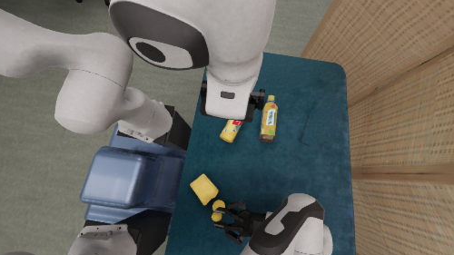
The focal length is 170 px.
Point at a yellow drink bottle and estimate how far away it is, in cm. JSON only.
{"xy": [264, 132], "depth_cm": 69.3}
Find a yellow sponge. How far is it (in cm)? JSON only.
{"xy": [202, 182], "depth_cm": 66.4}
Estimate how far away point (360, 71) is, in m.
0.958
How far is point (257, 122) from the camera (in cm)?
76.1
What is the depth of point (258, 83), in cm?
81.1
